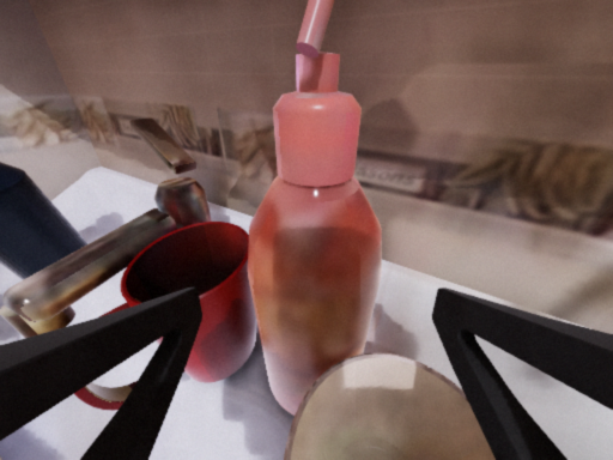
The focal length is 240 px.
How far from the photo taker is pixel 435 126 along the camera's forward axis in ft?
0.46

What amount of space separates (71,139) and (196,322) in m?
0.44

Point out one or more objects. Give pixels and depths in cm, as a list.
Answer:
- pink bottle (329, 244): 8.6 cm
- brownish metal tap (53, 310): 12.8 cm

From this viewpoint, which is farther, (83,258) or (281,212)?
(83,258)

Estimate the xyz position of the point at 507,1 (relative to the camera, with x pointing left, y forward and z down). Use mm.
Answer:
(-90, 106, -102)

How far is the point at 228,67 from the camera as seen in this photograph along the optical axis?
19.2 cm

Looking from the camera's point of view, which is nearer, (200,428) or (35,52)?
(200,428)

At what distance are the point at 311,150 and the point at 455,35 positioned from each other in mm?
111

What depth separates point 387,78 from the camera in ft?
0.47

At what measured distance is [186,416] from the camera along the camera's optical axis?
19.8 centimetres

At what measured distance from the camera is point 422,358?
18.7cm

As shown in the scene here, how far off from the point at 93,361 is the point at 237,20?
21.5 cm

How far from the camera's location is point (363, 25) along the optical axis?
0.14m

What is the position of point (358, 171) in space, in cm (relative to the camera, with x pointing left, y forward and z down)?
(-3.9, 17.7, -4.3)

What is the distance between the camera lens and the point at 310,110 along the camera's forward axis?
0.235ft

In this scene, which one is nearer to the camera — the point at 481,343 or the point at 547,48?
the point at 547,48

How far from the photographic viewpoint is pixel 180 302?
76 millimetres

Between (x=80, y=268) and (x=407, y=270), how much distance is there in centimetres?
21.7
